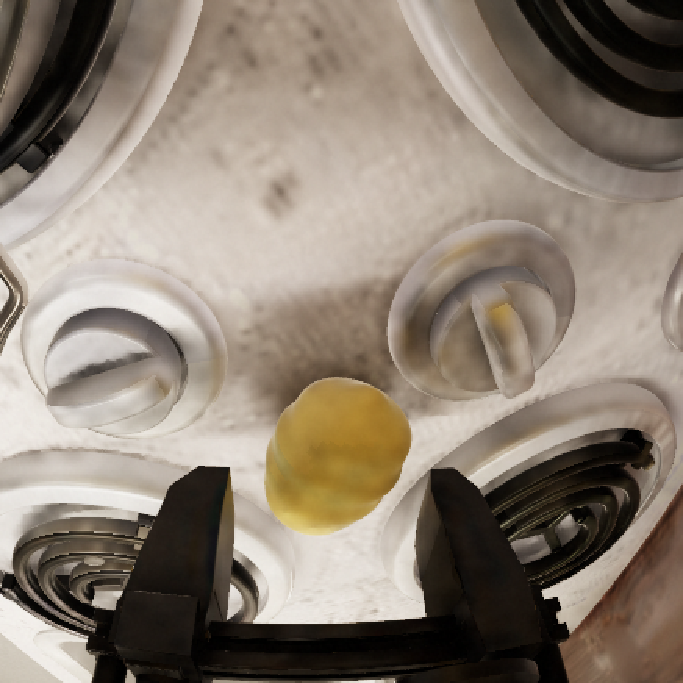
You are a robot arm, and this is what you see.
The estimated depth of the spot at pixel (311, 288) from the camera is 12cm.
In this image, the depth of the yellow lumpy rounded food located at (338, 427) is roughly 11cm.
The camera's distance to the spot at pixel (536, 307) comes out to 12cm.
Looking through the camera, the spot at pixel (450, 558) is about 10cm away.
